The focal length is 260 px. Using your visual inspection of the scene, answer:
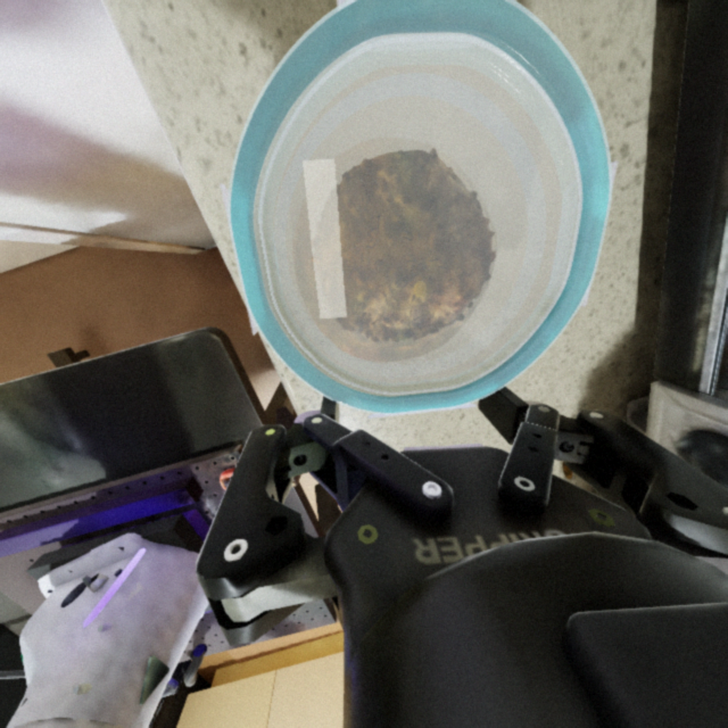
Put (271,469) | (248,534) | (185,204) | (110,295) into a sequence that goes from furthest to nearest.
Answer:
(110,295), (185,204), (271,469), (248,534)

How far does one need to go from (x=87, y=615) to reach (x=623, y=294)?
59.9 cm

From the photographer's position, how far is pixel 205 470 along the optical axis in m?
0.358

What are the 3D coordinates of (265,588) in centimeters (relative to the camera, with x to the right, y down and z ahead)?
(-2.3, 5.3, 6.2)

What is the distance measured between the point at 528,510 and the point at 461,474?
0.020 meters

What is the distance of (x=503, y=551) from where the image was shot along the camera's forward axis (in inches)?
1.56

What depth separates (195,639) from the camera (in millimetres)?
489

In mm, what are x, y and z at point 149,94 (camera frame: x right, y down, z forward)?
(-125, -157, 154)

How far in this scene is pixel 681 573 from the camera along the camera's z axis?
3.5 cm

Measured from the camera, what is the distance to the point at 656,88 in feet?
0.553

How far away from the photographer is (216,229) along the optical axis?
0.178 m

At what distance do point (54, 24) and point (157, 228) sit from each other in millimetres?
503

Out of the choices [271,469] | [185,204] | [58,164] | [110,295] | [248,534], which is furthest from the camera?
[110,295]

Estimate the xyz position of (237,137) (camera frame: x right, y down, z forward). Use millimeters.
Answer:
(-77, -139, 161)

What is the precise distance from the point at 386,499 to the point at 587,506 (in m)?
0.056

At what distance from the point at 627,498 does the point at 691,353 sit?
6.45 inches

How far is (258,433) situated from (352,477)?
0.041 meters

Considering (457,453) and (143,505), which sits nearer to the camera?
(457,453)

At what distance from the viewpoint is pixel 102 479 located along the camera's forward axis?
36.9cm

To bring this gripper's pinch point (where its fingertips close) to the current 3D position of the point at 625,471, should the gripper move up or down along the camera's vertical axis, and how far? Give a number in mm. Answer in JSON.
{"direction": "down", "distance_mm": 24}

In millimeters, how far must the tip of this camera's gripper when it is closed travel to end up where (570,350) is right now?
165

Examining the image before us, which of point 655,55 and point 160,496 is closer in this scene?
point 655,55

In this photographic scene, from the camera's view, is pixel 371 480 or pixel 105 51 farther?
pixel 105 51

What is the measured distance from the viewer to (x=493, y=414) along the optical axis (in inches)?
5.79

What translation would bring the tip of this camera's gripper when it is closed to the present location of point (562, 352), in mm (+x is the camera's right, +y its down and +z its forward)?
(145, -25, 56)

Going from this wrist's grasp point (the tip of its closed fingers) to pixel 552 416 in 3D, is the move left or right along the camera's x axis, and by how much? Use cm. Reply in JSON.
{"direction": "right", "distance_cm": 5.2}

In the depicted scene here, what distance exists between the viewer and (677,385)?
194 mm
